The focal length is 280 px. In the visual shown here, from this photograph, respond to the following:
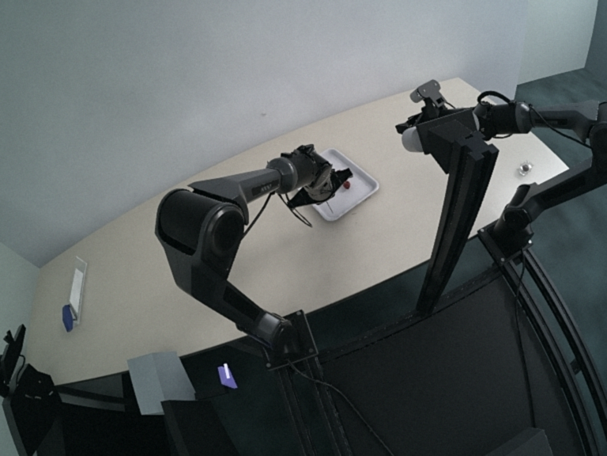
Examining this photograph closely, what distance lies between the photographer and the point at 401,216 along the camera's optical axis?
0.731 metres

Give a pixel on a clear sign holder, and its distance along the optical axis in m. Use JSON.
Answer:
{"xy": [75, 302], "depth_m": 0.869}

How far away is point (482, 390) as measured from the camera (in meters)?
0.453

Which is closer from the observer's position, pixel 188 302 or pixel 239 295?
pixel 239 295

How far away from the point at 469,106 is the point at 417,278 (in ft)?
2.852

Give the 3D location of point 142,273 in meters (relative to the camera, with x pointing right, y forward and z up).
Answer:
(-0.573, 0.884, -0.162)

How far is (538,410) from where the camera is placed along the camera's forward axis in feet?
1.227

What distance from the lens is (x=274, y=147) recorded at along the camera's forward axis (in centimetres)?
103.6

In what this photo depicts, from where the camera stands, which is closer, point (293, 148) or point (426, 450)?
point (426, 450)

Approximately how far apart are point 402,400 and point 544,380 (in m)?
0.349

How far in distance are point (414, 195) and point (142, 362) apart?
2.825 ft

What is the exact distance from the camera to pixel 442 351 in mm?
530

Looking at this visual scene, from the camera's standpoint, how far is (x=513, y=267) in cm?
54.9

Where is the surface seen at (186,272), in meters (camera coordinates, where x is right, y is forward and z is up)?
(-0.128, 0.289, -0.049)

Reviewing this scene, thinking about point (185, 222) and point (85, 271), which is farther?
point (85, 271)

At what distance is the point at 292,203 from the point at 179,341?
1.664ft

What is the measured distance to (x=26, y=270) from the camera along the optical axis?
1.065 m

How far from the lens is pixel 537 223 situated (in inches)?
50.37
